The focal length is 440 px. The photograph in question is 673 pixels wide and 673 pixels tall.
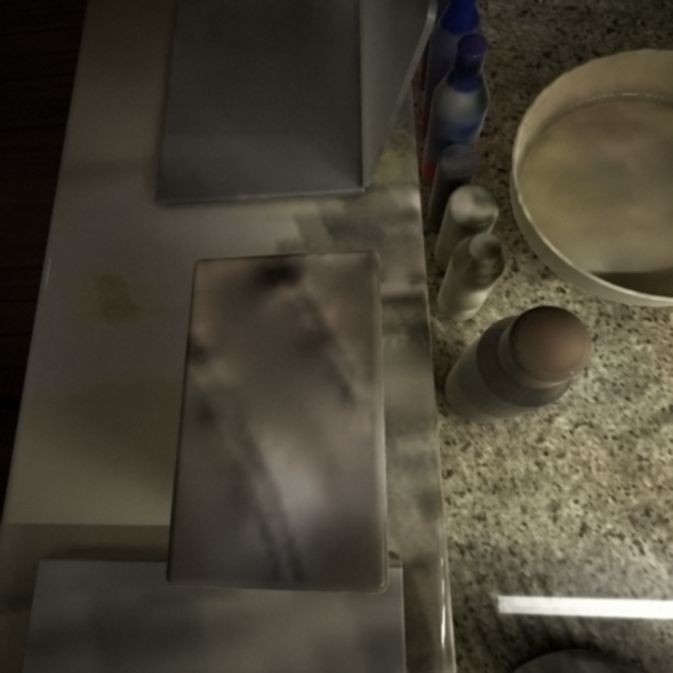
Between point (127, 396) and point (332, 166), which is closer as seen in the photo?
point (127, 396)

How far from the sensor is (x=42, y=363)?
1.454 feet

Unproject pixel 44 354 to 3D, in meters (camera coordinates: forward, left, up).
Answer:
(0.445, 0.293, -0.018)

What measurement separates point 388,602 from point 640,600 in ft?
0.99

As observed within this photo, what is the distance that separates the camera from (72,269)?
468 mm

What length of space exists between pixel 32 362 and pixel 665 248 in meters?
0.67

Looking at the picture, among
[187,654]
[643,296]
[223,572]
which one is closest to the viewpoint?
[223,572]

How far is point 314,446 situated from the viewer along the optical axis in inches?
9.46

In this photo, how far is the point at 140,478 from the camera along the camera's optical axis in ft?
1.32

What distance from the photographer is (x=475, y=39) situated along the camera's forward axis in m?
0.41

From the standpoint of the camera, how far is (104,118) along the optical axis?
51.6cm

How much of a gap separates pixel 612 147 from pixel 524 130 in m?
0.11

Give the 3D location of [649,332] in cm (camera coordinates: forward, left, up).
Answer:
(51.2, -36.1, 0.4)

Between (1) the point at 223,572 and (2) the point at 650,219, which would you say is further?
(2) the point at 650,219

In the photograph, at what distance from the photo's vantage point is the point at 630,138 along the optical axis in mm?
509

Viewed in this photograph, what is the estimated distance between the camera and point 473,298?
1.496 ft

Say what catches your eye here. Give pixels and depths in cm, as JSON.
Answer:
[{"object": "bottle", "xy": [492, 401], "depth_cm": 35.7}]

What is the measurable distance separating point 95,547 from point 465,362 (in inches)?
14.39
